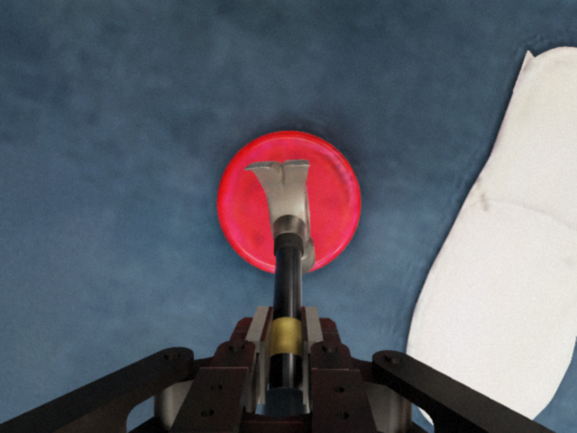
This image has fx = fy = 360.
Input: I need to know if pixel (392, 86) is closer than 5 in to the camera.
Output: no
Input: Give the 3D distance separating pixel (120, 267) and pixel (491, 184). I need it in inches.
Output: approximately 10.3 in
Input: How far into the scene is pixel (339, 144), counting from the camera? I need it in inches.
Output: approximately 9.8 in
Input: Give the 3D distance separating pixel (392, 86) and pixel (43, 344). I need it in inches.
Output: approximately 12.0 in
Input: If I'm looking through this camera, how far away is pixel (122, 32)? I need it in inches.
Output: approximately 10.0 in
Input: Pixel (122, 32) to pixel (339, 144), how far? I need it in inches.
Output: approximately 6.7 in
Input: How far away does pixel (491, 184) sit from the point where this was shot? I need it in inches.
Output: approximately 9.5 in
